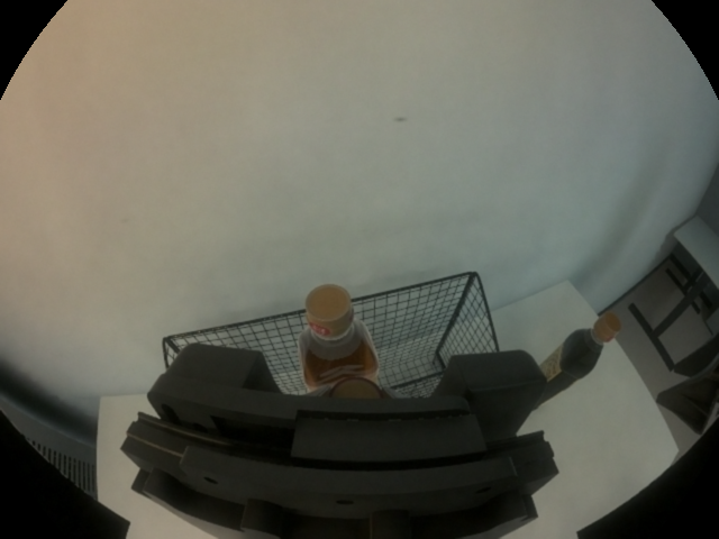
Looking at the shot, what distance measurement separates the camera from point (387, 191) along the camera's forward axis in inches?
10.21

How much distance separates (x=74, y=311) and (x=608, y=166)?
2.885ft

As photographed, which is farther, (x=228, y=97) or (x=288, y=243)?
(x=288, y=243)

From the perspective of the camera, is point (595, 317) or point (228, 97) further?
point (595, 317)

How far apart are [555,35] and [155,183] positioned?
42.2 cm

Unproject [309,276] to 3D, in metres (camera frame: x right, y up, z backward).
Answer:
(-0.057, -0.008, -0.309)

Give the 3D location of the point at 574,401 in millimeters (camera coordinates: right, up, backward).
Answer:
(421, -259, -375)

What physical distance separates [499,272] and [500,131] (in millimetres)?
264

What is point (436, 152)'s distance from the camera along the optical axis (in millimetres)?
242

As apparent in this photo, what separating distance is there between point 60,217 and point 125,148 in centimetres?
11.5

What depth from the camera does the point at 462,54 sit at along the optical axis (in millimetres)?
174

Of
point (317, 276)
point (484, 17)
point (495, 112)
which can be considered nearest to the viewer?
point (484, 17)

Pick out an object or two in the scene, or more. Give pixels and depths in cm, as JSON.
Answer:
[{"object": "black wire rack", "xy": [427, 377], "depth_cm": 25.3}, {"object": "black seasoning bottle", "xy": [576, 355], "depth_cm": 26.3}]

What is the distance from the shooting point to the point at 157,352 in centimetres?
32.1

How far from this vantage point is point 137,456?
2.9 centimetres

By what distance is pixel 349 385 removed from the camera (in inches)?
5.70

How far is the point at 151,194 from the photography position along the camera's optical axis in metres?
0.182

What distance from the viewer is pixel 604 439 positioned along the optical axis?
0.995 feet
